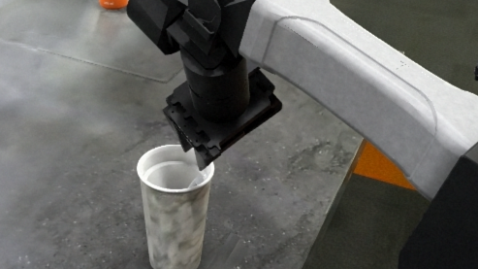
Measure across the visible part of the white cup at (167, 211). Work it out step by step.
Actual size ≈ 7.6 cm
Opposite edges: (143, 211), (207, 211)
Apparent size = 207 - 143 = 64 px
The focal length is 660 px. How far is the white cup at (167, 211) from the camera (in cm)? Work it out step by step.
Distance from the camera = focal length × actual size / apparent size = 660 × 7.6 / 64 = 78.4 cm
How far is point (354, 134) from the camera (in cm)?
110.4
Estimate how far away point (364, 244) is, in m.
2.255
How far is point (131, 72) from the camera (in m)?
1.285
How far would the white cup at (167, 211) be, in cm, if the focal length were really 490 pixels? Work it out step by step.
Distance from the camera = focal length × actual size / apparent size = 490 × 7.6 / 64 = 58.2 cm
